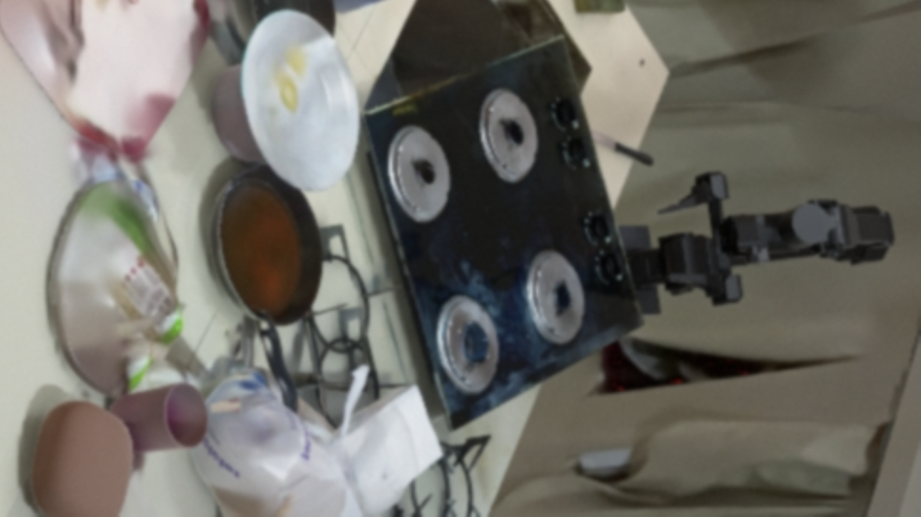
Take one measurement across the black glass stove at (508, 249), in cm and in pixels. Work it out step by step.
True size ≈ 46.0 cm
Edge pixels: (458, 74), (545, 378)
Size in pixels = √((545 − 458)² + (378 − 74)²) = 316 px
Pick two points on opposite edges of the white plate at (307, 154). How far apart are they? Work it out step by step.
True size ≈ 24.2 cm
Edge pixels: (300, 13), (300, 189)
Size in pixels = 189 − 13 = 176 px
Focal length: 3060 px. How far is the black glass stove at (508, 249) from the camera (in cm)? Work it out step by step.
Distance = focal length × true size / size in pixels = 3060 × 46.0 / 316 = 445.4 cm
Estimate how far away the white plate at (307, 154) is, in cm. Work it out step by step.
Distance = focal length × true size / size in pixels = 3060 × 24.2 / 176 = 420.8 cm
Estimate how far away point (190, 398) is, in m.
3.78
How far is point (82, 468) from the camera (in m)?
3.62
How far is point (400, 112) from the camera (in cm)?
430.5
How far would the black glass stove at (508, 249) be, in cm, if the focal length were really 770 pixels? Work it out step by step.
Distance = focal length × true size / size in pixels = 770 × 46.0 / 316 = 112.1 cm
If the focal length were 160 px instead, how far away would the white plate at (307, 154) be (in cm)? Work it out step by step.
Distance = focal length × true size / size in pixels = 160 × 24.2 / 176 = 22.0 cm
